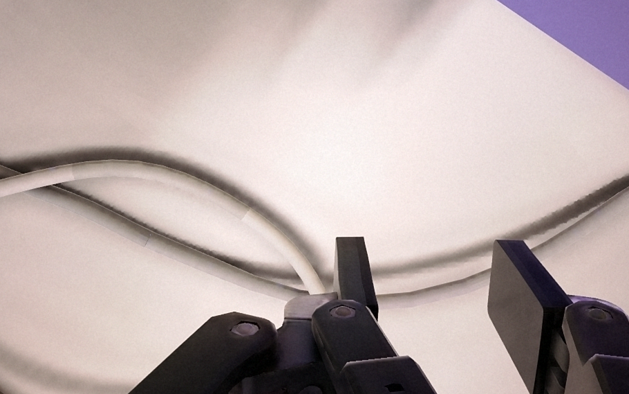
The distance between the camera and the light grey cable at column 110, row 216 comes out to 12.1 inches.
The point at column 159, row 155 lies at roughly 12.0 inches from the camera.
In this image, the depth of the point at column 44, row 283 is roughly 13.0 inches.
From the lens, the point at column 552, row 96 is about 11.6 inches away.
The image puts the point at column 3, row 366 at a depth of 13.7 inches.
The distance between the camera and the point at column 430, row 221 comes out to 12.5 inches.
